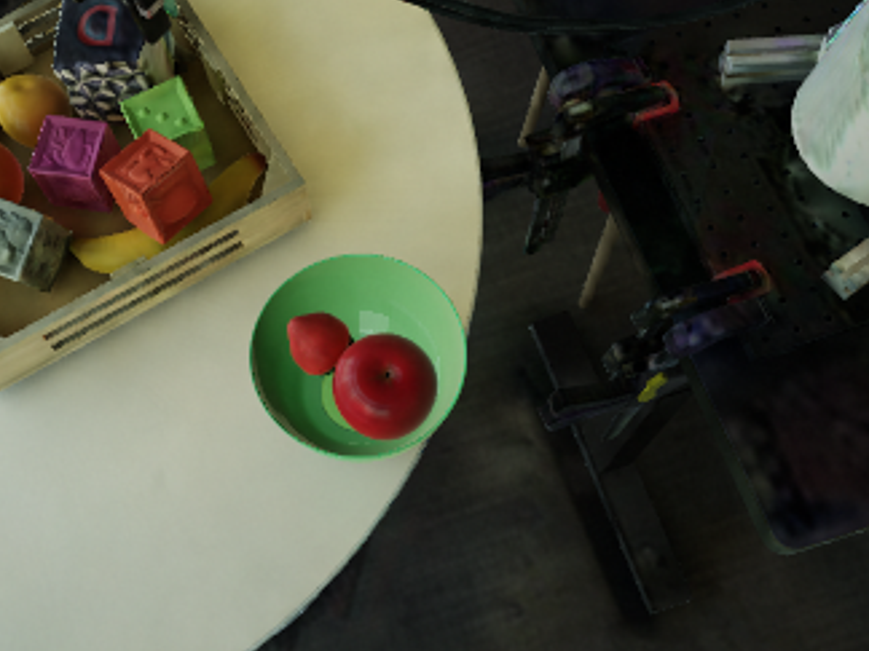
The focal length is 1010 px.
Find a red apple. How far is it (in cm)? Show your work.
Location: (398, 376)
Opposite edges: (384, 332), (384, 438)
Apparent span = 438 - 332 = 106 px
Actual span ≈ 7.5 cm
Distance from the camera = focal length * actual span / apparent span = 1010 * 7.5 / 106 = 71.5 cm
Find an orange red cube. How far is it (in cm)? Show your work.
Location: (138, 172)
Opposite edges: (127, 147), (189, 222)
Apparent span = sqrt((189 - 127)^2 + (222 - 147)^2) = 97 px
Actual span ≈ 7.3 cm
Distance from the camera = focal length * actual span / apparent span = 1010 * 7.3 / 97 = 76.0 cm
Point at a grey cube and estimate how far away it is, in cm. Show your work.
Location: (28, 247)
Opposite edges: (5, 276), (32, 209)
Apparent span = sqrt((32 - 5)^2 + (276 - 209)^2) = 72 px
Actual span ≈ 5.7 cm
Distance from the camera = focal length * actual span / apparent span = 1010 * 5.7 / 72 = 80.0 cm
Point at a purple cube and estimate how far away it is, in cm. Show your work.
Location: (63, 175)
Opposite edges: (69, 205), (81, 118)
Apparent span = sqrt((81 - 69)^2 + (205 - 118)^2) = 88 px
Actual span ≈ 7.4 cm
Distance from the camera = focal length * actual span / apparent span = 1010 * 7.4 / 88 = 84.9 cm
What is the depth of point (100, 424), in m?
0.80
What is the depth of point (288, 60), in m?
0.88
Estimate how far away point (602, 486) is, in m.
1.70
